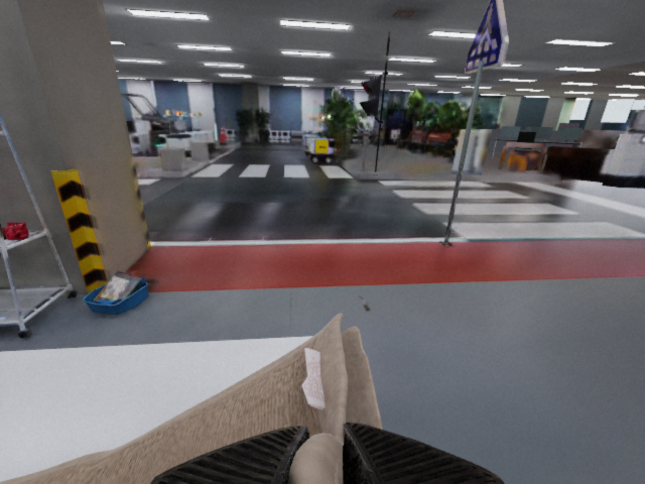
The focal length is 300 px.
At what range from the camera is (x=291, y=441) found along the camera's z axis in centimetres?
8.5

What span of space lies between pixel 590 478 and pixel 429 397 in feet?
1.751

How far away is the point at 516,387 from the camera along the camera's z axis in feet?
4.459

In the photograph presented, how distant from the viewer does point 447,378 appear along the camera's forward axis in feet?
4.588

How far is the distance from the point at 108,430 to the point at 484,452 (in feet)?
4.092

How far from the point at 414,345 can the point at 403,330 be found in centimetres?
12.8

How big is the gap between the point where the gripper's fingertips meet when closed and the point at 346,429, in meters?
0.017

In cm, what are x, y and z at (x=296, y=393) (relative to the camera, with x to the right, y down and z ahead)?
(-1.3, 7.4, 14.8)

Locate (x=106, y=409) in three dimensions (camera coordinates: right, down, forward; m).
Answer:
(-0.234, 0.182, 0.328)

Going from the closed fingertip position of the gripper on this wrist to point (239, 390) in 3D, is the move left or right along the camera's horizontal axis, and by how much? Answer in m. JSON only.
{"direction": "left", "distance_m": 0.050}

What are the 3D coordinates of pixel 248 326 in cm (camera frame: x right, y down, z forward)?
(-42.1, 47.8, 172.1)

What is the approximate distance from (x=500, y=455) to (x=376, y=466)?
4.513 feet

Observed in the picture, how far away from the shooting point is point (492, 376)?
1416 millimetres

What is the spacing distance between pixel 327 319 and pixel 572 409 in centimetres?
117.4

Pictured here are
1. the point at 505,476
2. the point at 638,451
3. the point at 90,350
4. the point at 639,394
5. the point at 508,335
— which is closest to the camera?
the point at 90,350

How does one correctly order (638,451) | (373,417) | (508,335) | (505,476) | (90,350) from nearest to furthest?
(373,417)
(90,350)
(505,476)
(638,451)
(508,335)

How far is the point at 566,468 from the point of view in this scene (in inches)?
40.96

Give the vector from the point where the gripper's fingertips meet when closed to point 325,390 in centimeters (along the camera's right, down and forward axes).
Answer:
(0.0, -0.6, 2.5)

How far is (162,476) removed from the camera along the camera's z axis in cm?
6.5

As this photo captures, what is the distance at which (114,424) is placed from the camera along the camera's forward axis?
0.313 m

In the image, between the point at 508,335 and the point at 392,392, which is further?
the point at 508,335

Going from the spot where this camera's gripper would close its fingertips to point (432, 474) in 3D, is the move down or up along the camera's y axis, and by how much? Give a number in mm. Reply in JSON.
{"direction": "up", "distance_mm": 18}

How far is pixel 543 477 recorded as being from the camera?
1.012m

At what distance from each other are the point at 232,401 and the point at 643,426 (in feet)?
5.864

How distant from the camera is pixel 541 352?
5.178 feet

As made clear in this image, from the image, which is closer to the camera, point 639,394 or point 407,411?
point 407,411
